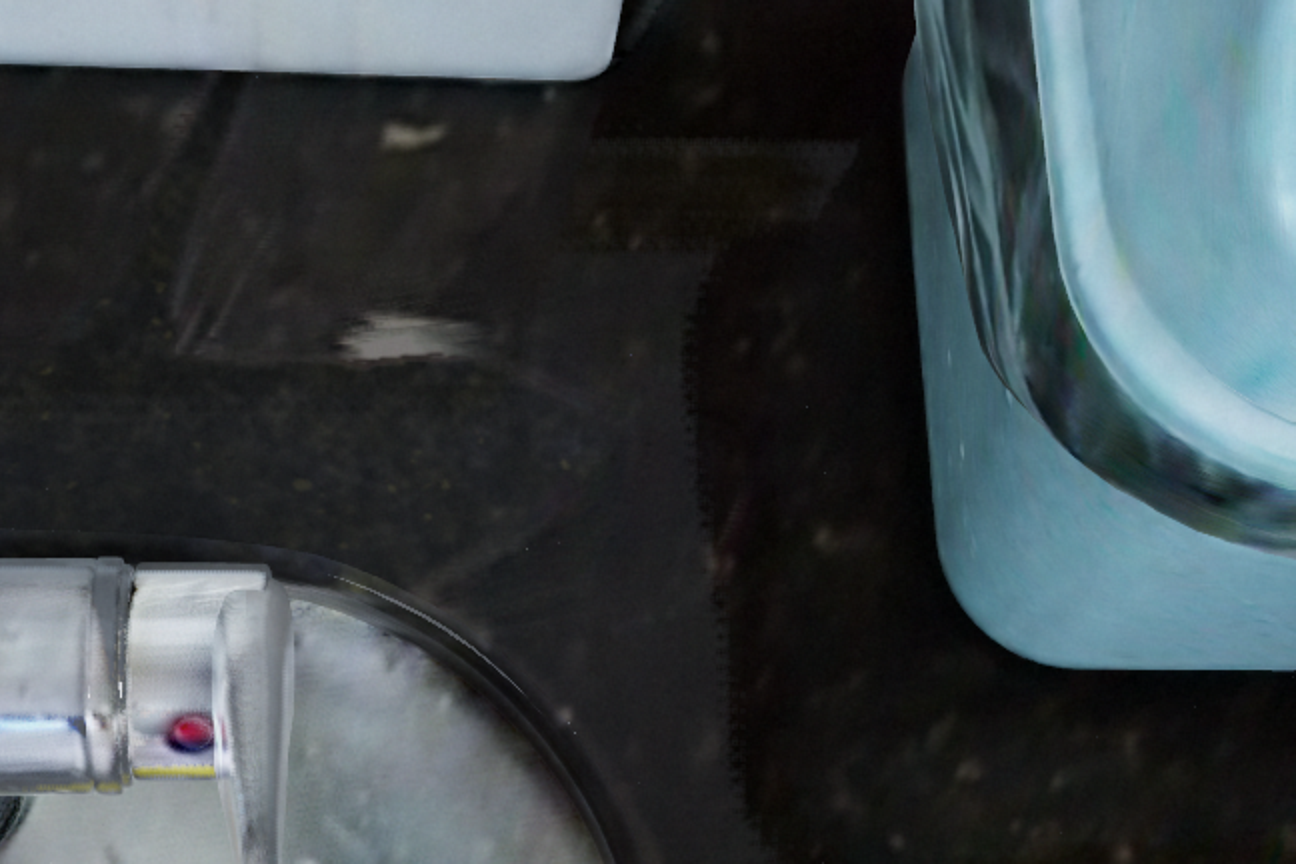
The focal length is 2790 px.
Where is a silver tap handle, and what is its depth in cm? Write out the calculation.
Location: (229, 701)
Opposite edges: (128, 713), (294, 713)
Size in pixels = 294 - 128 = 166 px
True size: about 3.5 cm
Depth = focal length * true size / size in pixels = 2790 * 3.5 / 166 = 58.8 cm
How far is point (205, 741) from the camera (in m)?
0.57
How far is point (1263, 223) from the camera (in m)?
0.46
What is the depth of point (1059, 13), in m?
0.51
